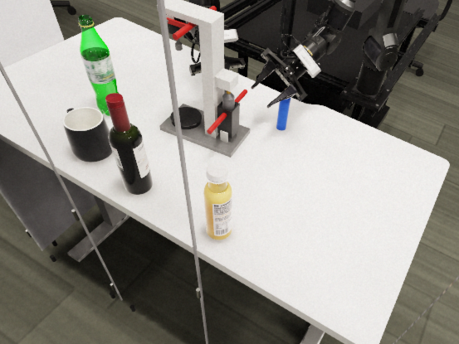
Input: the dark wine bottle located at (137, 158) broader than 10 cm
Output: No.
Input: Which has more distance from the camera: the orange juice bottle located at (222, 225) or the black mug located at (88, 127)?
Output: The farther one is the black mug.
